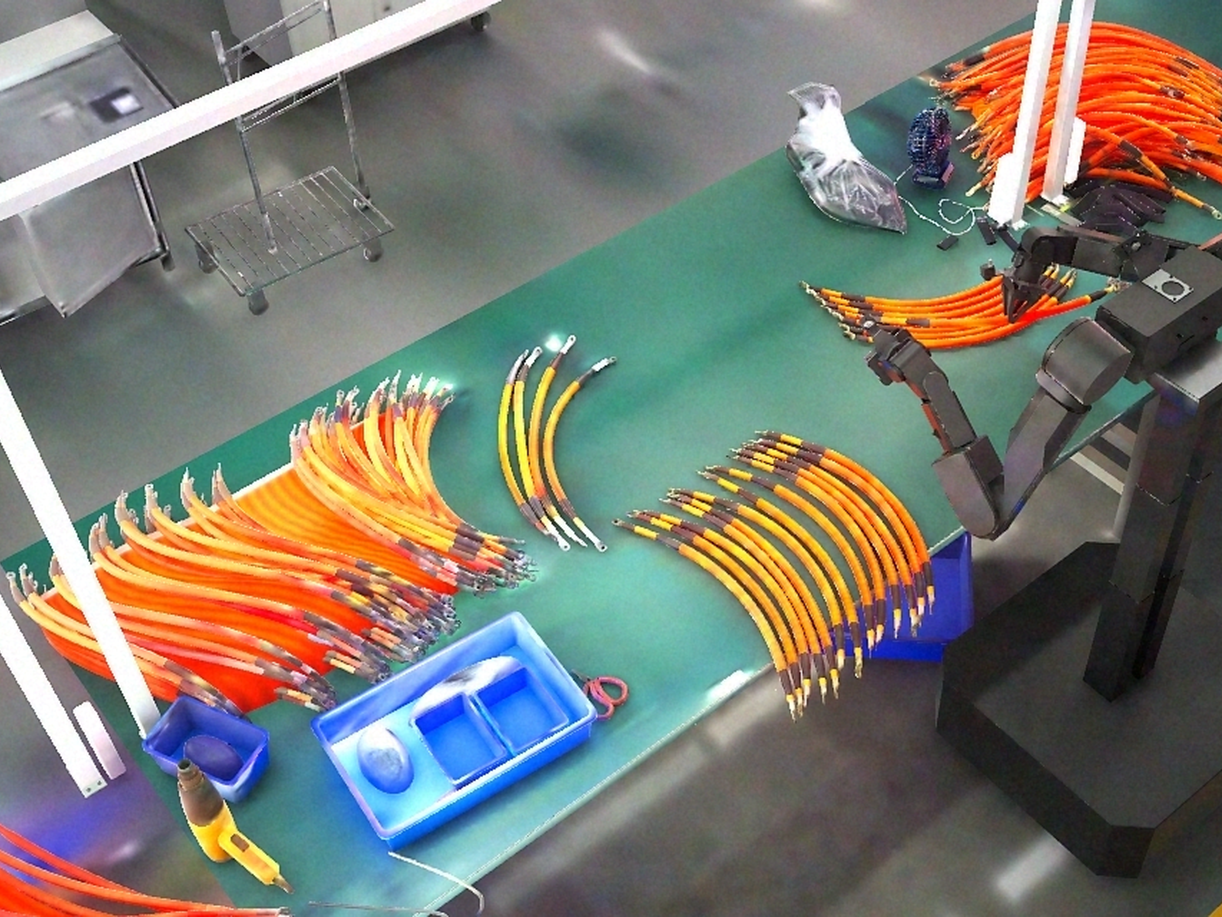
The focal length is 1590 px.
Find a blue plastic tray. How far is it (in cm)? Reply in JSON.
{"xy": [426, 780], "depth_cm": 283.8}
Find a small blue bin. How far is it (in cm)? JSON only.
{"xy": [188, 718], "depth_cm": 290.3}
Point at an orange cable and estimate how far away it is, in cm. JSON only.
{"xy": [920, 592], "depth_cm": 307.6}
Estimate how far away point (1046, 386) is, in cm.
282.8
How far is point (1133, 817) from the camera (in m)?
3.30
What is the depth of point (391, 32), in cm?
235.9
